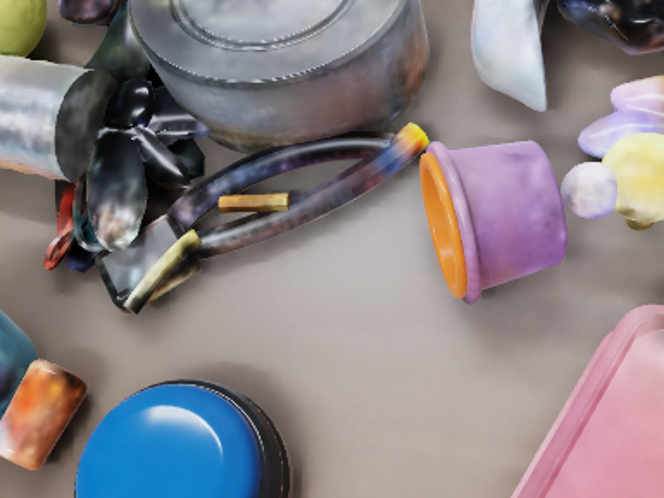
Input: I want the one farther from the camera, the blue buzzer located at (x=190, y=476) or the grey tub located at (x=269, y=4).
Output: The grey tub
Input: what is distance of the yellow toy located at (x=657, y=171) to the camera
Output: 36.2 cm
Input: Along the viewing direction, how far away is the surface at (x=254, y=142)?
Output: 44.4 cm
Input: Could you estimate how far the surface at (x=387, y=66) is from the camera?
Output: 41.5 cm
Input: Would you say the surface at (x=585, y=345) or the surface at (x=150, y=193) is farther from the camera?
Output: The surface at (x=150, y=193)
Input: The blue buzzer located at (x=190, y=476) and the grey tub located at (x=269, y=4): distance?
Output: 20.8 cm
